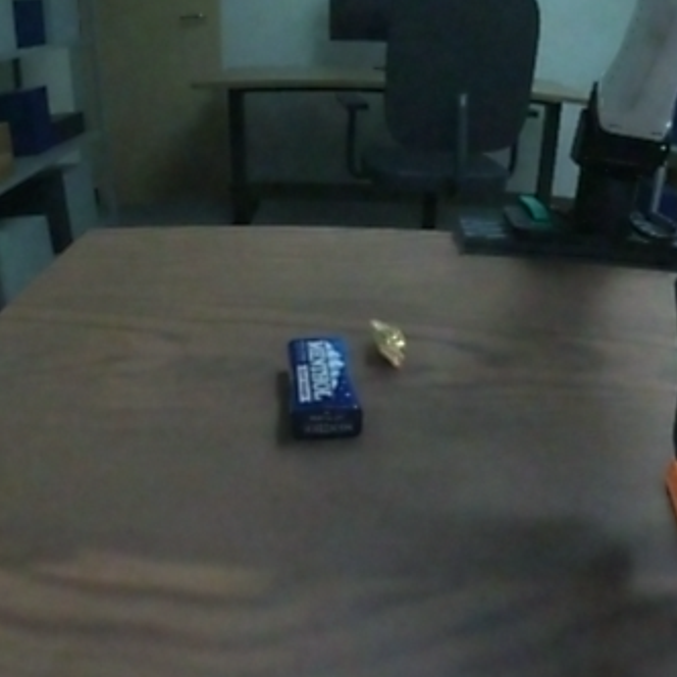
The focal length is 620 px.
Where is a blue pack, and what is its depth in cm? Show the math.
Position in the image: (325, 404)
Opposite edges: (291, 389), (354, 387)
Size in the image = sqrt((354 - 291)^2 + (389 - 387)^2) = 63 px
Real size: about 3.5 cm
Distance = focal length * real size / size in the image = 620 * 3.5 / 63 = 34.4 cm
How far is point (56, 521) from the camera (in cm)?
28.8
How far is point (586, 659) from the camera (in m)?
0.218
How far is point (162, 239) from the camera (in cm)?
61.8
